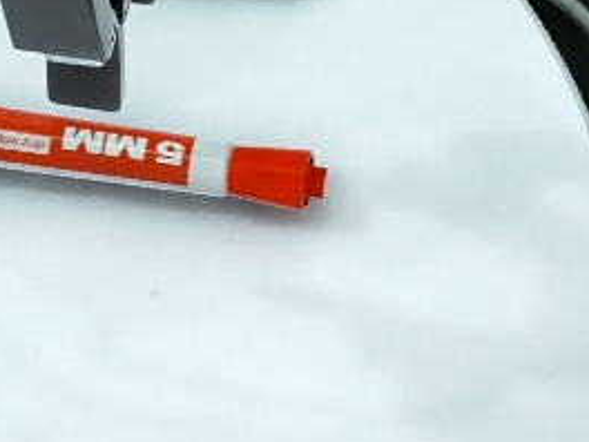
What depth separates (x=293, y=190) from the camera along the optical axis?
4.336 ft

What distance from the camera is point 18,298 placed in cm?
131.2

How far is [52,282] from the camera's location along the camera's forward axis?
1.316 m

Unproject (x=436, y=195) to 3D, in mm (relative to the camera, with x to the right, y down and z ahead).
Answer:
(42, -8, 1339)

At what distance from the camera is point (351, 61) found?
1.375 metres

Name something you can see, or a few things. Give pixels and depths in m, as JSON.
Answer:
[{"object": "marker", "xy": [94, 155], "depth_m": 1.329}]

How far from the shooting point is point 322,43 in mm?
1380

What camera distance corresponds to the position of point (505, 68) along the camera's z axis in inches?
54.07

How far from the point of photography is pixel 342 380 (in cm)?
129.1

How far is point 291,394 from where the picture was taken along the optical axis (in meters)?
1.288

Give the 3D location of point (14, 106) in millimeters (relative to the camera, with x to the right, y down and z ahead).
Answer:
(-85, -35, 1363)
